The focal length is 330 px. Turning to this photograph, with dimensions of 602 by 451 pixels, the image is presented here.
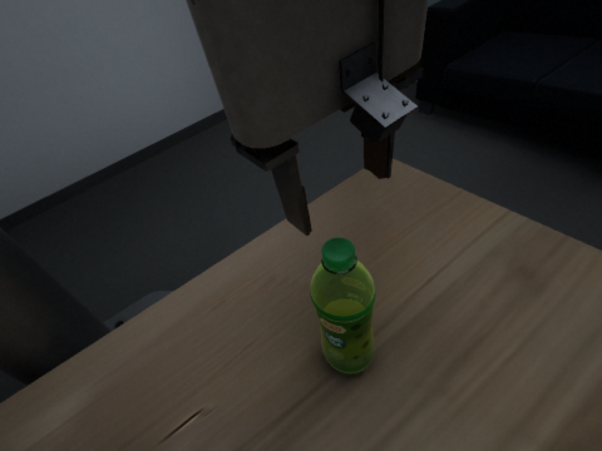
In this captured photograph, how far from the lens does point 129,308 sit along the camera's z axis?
40.21 inches

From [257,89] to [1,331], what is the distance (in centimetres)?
54.3

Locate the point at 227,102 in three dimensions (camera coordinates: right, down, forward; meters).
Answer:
(-0.042, -0.069, 0.181)

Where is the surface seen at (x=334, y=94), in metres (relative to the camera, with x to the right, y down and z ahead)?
(0.018, -0.078, 0.202)

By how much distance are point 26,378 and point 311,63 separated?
2.205 feet

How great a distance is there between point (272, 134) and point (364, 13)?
0.081 m

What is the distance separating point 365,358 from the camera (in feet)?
1.327

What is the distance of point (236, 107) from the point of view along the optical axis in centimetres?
17.8

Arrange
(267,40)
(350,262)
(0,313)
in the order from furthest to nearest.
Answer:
(0,313)
(350,262)
(267,40)

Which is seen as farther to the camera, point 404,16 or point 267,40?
point 404,16

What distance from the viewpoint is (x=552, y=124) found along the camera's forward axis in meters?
1.764

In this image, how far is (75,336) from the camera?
0.547 m

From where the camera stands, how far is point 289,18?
157 mm

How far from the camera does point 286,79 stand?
17.4cm

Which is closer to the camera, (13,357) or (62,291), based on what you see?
(13,357)

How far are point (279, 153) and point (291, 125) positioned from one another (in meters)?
0.019

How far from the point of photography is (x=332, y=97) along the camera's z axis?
20.2 cm
